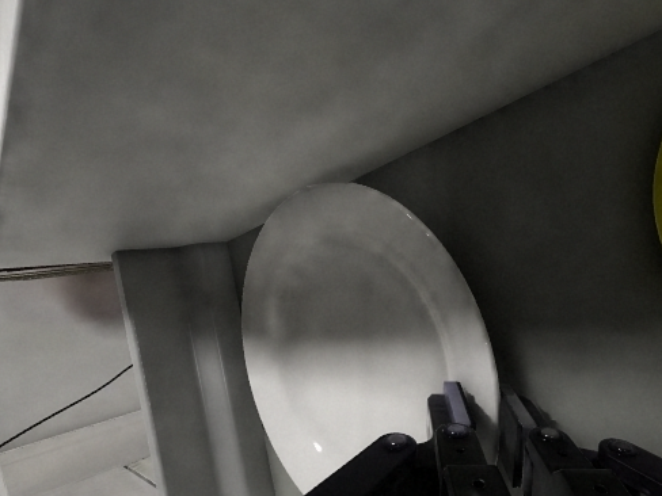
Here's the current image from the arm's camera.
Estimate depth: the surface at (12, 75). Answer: around 0.103 metres
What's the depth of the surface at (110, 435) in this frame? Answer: around 1.120 metres
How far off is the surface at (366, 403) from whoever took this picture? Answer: around 0.207 metres
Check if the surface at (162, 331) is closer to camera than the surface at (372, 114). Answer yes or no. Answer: no
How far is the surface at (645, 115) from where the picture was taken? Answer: around 0.112 metres
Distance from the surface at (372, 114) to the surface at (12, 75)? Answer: around 0.090 metres
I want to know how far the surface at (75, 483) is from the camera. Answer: around 0.758 metres
